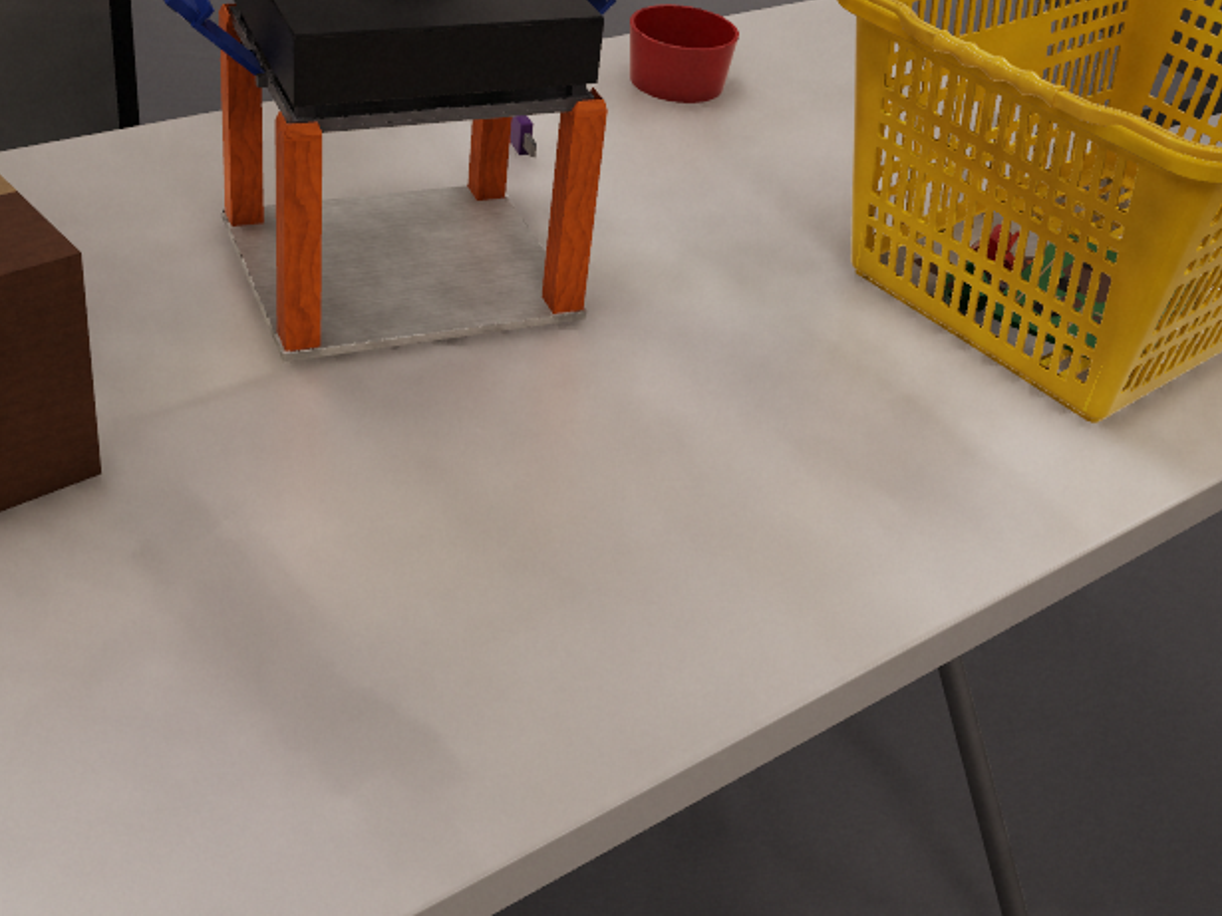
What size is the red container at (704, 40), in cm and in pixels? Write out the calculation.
Actual size ~ 7.4 cm
Opposite edges: (630, 53), (733, 53)
Size in pixels = 733 - 630 = 103 px
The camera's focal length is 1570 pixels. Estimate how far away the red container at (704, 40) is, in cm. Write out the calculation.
Distance = focal length * actual size / size in pixels = 1570 * 7.4 / 103 = 112.8 cm
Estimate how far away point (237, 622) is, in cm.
65.8
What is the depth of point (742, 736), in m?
0.644
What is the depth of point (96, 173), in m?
0.943
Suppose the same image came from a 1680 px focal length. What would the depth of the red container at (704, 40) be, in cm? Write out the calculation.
Distance = focal length * actual size / size in pixels = 1680 * 7.4 / 103 = 120.7 cm
